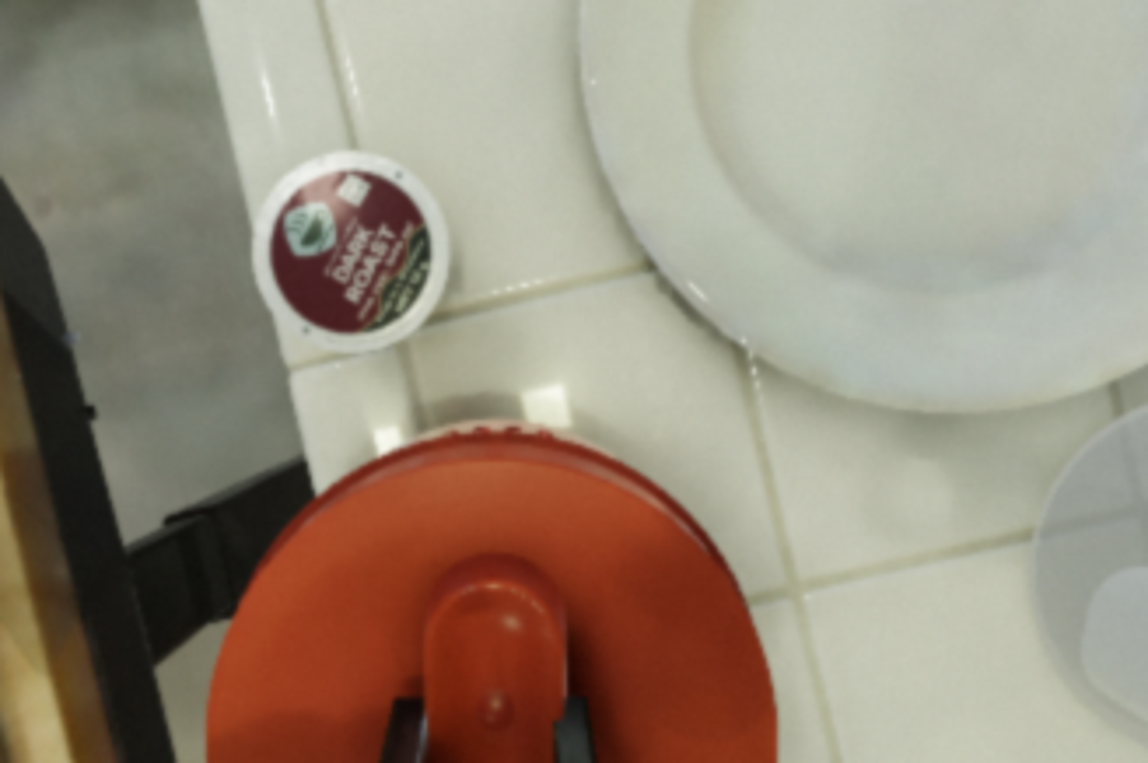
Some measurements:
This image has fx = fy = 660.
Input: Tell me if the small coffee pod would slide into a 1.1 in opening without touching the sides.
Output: no
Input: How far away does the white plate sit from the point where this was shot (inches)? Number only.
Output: 7.8
